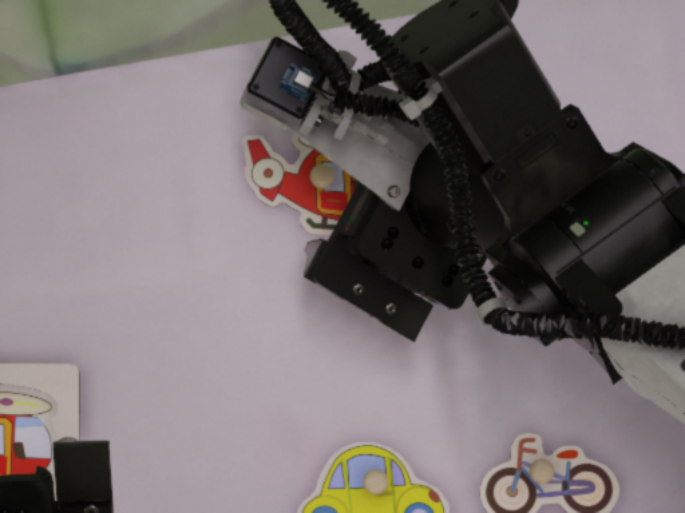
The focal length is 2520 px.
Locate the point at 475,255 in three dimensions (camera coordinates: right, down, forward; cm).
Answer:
(5.5, 0.0, 103.9)

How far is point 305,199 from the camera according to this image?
51.18 inches

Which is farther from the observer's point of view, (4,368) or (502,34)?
(4,368)

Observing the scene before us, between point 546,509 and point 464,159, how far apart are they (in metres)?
0.300

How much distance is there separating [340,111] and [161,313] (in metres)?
0.210

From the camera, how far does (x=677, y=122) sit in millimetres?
1312

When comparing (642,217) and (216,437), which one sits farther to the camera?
(216,437)

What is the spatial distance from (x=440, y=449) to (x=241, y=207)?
0.531 feet

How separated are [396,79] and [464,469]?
0.312 meters

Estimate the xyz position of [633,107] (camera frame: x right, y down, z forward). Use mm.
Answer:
(152, -78, 1313)

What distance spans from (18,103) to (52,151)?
0.031 metres

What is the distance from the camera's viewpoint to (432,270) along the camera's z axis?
1.178 meters

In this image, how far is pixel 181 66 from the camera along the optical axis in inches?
51.66

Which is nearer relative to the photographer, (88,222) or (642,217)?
(642,217)

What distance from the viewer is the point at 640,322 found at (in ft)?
3.196

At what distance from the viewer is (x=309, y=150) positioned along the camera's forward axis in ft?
4.277

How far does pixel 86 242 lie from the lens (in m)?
1.299

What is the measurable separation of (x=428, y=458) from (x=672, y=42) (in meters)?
0.253

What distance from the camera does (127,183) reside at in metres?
1.303

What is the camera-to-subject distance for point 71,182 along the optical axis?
1303 millimetres

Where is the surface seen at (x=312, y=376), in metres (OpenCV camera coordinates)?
(-0.015, 0.061, 1.292)
